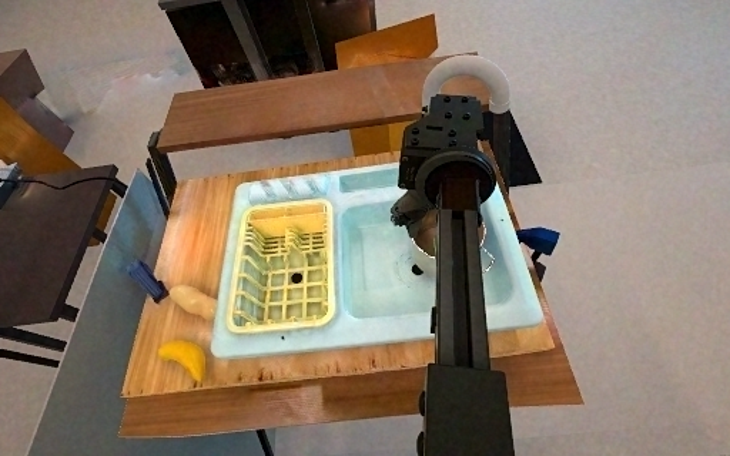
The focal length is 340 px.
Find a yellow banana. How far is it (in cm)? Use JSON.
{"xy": [180, 351], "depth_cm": 45.8}
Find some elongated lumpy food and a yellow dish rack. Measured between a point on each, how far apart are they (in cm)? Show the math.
Elongated lumpy food: pixel (183, 298), depth ~ 49.8 cm
Yellow dish rack: pixel (273, 217), depth ~ 49.9 cm
Offset across the image ~ 17.7 cm
Depth offset = 49.9 - 49.8 = 0.1 cm
Total distance = sqrt(offset across the image**2 + depth offset**2) = sqrt(17.7**2 + 0.1**2) = 17.7 cm
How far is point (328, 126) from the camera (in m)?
0.58
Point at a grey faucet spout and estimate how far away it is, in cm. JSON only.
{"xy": [441, 74], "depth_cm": 35.2}
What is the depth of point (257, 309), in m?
0.47
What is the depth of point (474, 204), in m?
0.19
